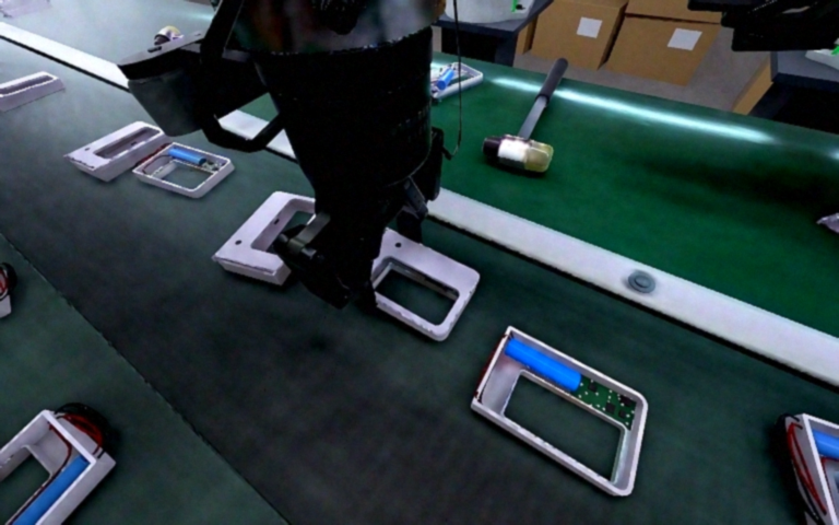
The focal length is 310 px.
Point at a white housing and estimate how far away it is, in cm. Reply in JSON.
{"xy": [517, 349], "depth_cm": 22.3}
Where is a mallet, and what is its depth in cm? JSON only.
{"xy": [520, 147], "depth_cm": 33.0}
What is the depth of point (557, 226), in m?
0.299
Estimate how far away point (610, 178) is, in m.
0.337
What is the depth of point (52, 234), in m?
0.333
